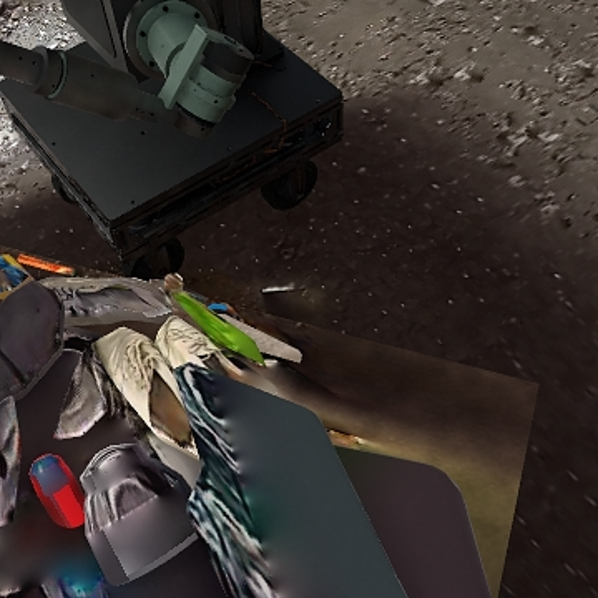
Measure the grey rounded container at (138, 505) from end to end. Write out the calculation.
Actual size ~ 16.0 cm
Edge pixels: (108, 447), (162, 563)
Apparent size = sqrt((162 - 108)**2 + (563 - 447)**2) = 128 px
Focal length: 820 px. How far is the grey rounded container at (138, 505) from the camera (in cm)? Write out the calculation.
Distance = focal length * actual size / apparent size = 820 * 16.0 / 128 = 102.5 cm
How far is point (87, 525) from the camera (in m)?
1.01
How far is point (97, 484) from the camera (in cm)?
101.0
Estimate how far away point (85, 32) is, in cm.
163.4
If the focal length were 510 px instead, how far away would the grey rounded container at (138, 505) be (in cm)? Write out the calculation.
Distance = focal length * actual size / apparent size = 510 * 16.0 / 128 = 63.8 cm
